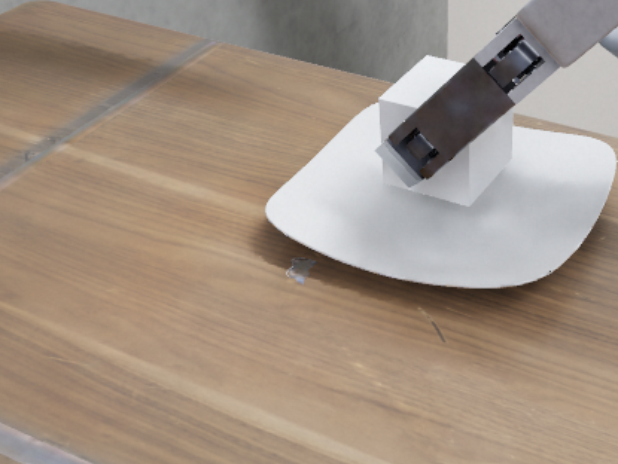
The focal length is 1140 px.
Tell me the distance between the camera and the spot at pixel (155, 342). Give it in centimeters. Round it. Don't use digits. Seventy centimetres.
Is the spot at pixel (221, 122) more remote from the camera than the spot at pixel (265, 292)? Yes.
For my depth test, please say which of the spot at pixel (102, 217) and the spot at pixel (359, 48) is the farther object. The spot at pixel (359, 48).
